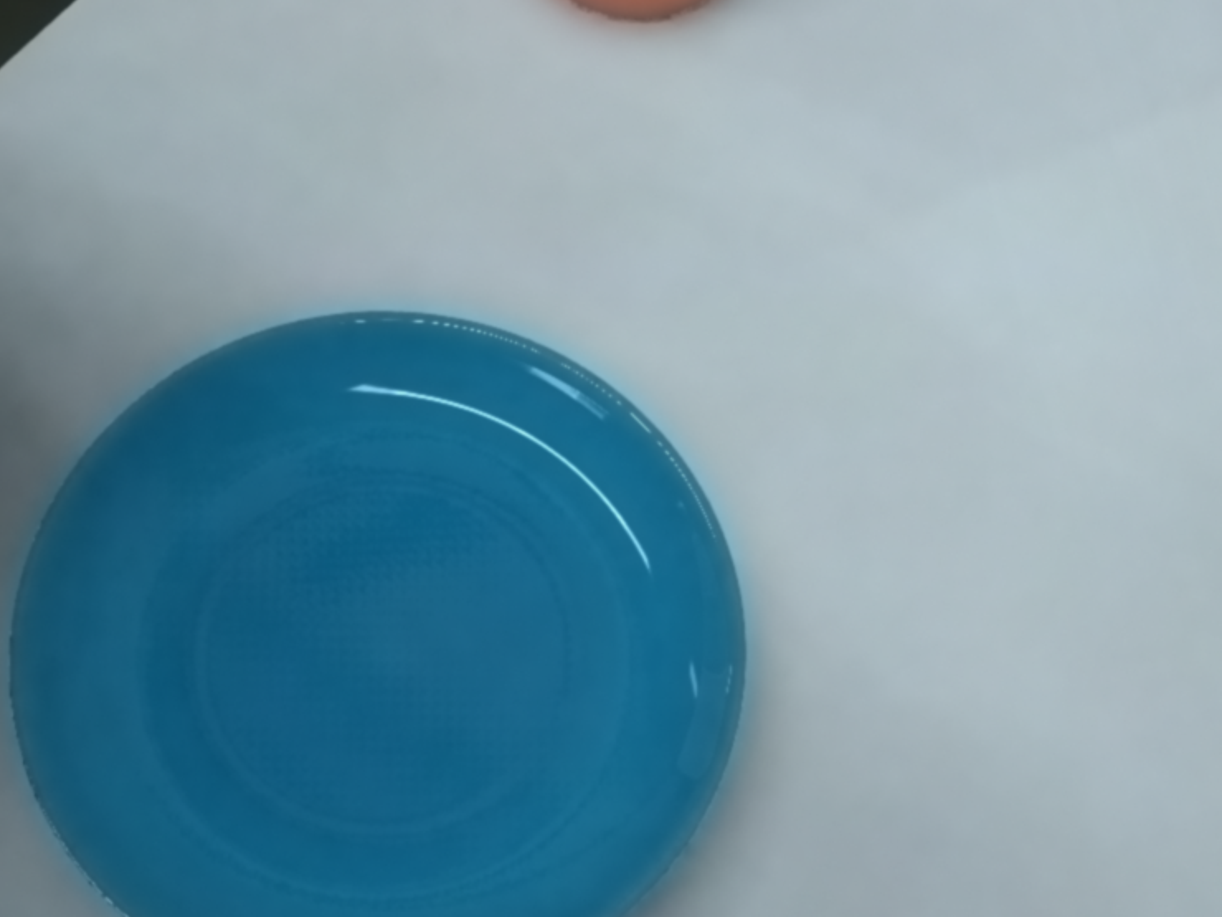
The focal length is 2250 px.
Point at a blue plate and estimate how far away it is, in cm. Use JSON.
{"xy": [238, 623], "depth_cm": 30.7}
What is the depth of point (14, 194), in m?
0.381
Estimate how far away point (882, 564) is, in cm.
37.0
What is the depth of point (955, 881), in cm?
34.8
